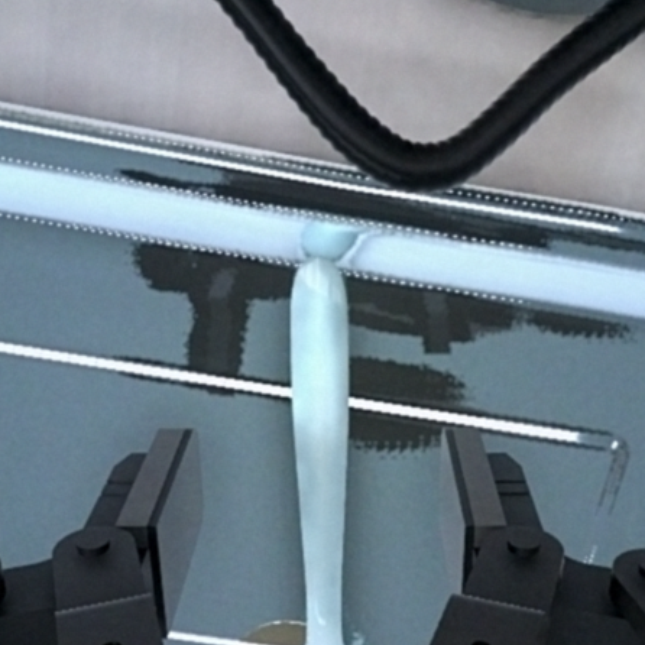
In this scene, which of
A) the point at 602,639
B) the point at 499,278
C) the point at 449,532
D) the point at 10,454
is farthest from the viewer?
the point at 10,454

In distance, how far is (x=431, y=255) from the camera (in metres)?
0.189

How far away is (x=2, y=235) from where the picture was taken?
20.1 centimetres

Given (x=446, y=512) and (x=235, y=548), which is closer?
(x=446, y=512)

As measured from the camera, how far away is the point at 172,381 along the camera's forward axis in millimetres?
212

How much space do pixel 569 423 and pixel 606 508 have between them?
25mm

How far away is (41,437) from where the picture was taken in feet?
0.716

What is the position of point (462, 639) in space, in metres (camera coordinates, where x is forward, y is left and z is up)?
(0.114, -0.017, -0.038)

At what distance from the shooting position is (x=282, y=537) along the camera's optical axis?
22.6 cm

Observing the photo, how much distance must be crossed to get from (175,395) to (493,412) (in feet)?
0.235

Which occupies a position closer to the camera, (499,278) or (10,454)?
(499,278)

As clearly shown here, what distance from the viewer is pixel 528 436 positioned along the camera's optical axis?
0.215 metres

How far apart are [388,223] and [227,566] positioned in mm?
98

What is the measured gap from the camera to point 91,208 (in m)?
0.192

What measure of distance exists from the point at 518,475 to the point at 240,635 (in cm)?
10.1

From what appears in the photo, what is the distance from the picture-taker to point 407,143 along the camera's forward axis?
119mm

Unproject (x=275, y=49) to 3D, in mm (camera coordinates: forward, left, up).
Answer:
(113, 5, 32)

